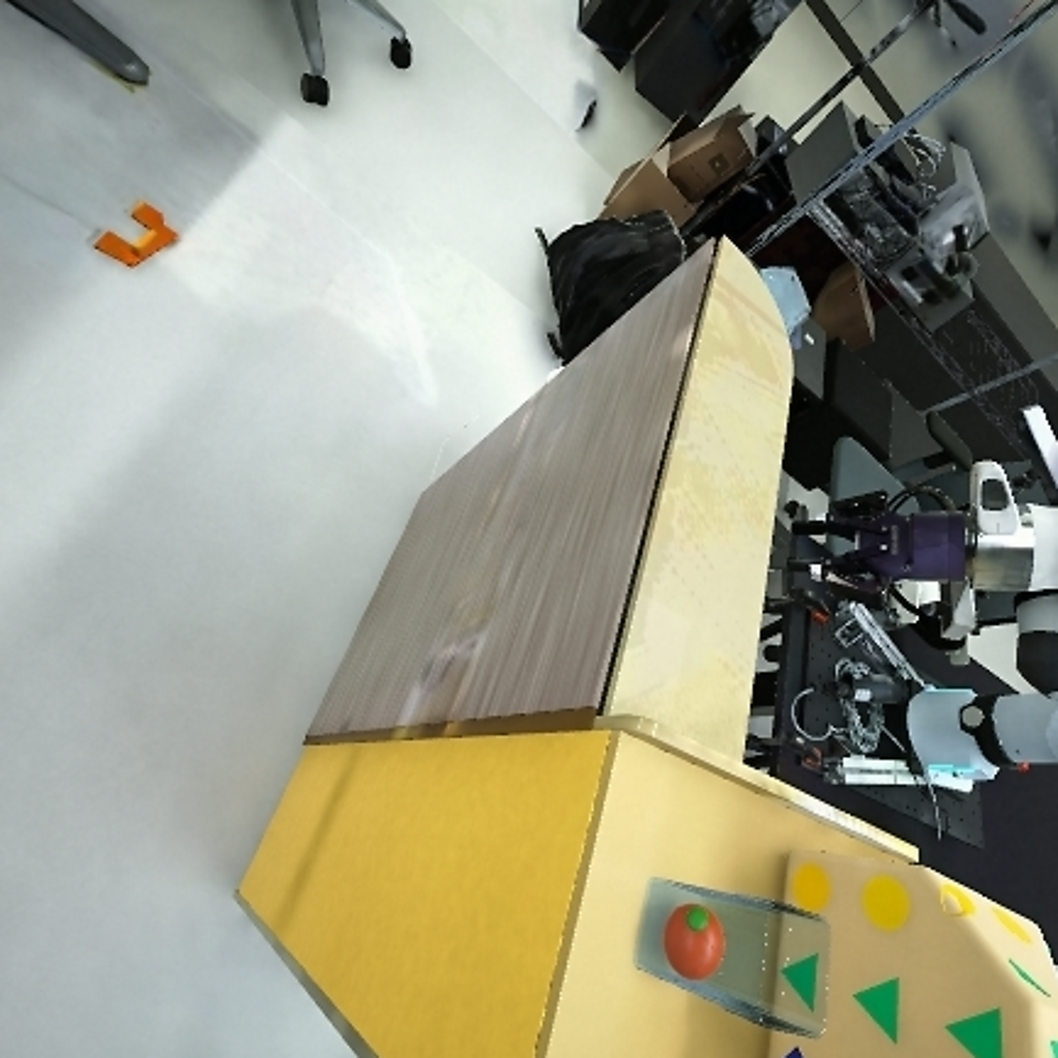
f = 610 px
Tell me: the transparent container @ <773, 939> or the orange bracket @ <125, 250>, which is nearer the camera? transparent container
What is the longest measurement of the transparent container @ <773, 939> (centimeters)? Just the number. 11.9
